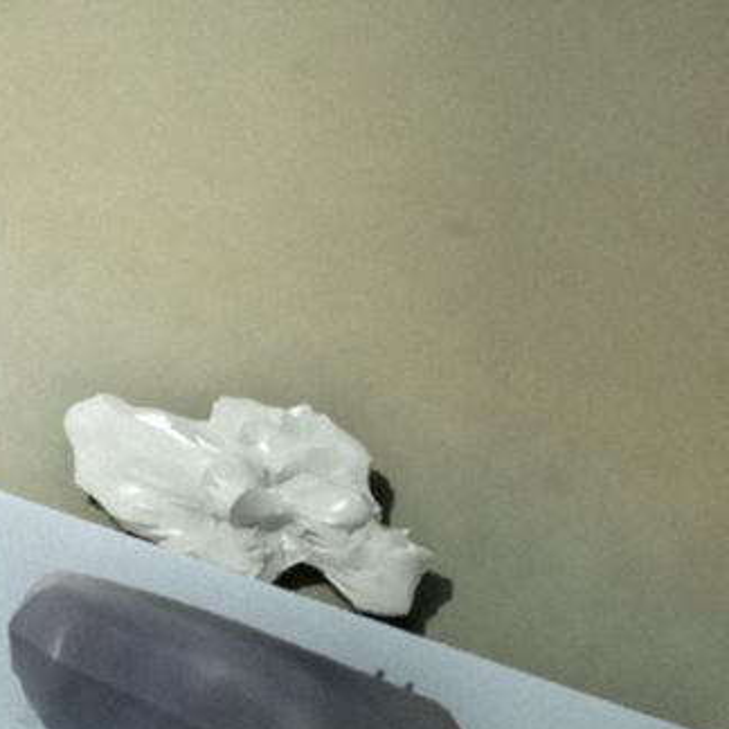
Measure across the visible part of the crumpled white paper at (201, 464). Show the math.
Actual span ~ 5.3 cm
Edges: (63, 418), (406, 533)
Span in the image = sqrt((406 - 63)**2 + (533 - 418)**2) = 362 px
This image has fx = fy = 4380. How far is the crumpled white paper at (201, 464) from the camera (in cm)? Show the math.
Depth = focal length * actual span / span in the image = 4380 * 5.3 / 362 = 64.1 cm
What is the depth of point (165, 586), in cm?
59.9
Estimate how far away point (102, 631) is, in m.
0.563
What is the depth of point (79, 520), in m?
0.605
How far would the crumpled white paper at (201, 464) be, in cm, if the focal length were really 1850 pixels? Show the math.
Depth = focal length * actual span / span in the image = 1850 * 5.3 / 362 = 27.1 cm
